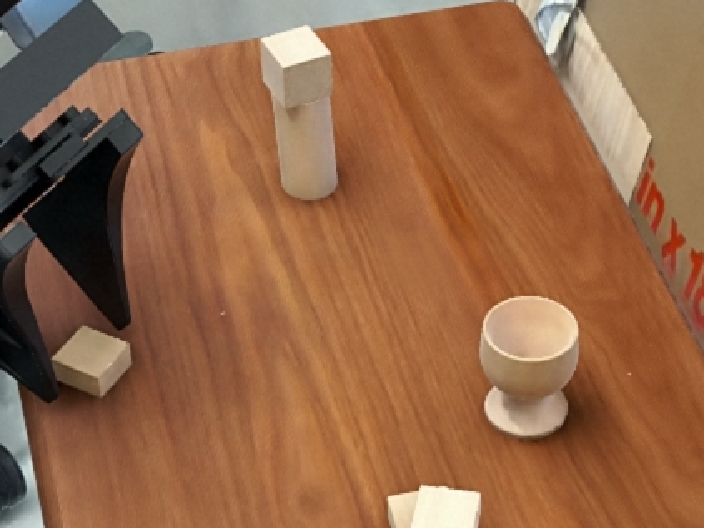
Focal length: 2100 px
Between the wooden goblet cup at (525, 365) and the surface at (619, 47), what's the distance?

approx 28.8 cm

distance camera the wooden goblet cup at (525, 365)

Roughly 99.9 cm.

distance from camera to the surface at (521, 252)?

Somewhere near 114.3 cm.

what is distance between the surface at (138, 250) and the surface at (596, 285)

My estimate is 25.0 cm.

So is the surface at (310, 59) further from the camera than 200 cm, would you say?

no

What depth would a depth sensor at the camera report for the surface at (596, 285)?

It's about 112.1 cm away.

Please determine how far apart the surface at (553, 377) and the surface at (310, 59) are.

The distance is about 23.8 cm.

